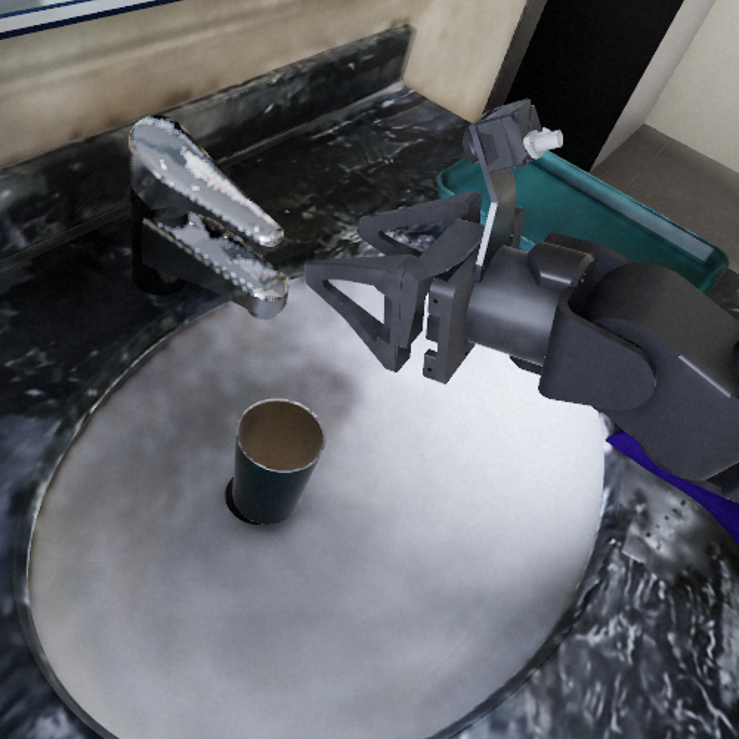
Distance, the spot at 185,194 to the silver tap lever @ 164,145? Roughly is fine.
~0.04 meters
Distance, the spot at 685,498 to the dark teal cup @ 275,482? Roughly is fine.
~0.32 meters
Distance, the spot at 560,108 to the spot at 569,377? Roughly is fine.
~1.96 meters
Distance, the spot at 625,688 to the spot at 250,288? Roughly is fine.
~0.34 meters
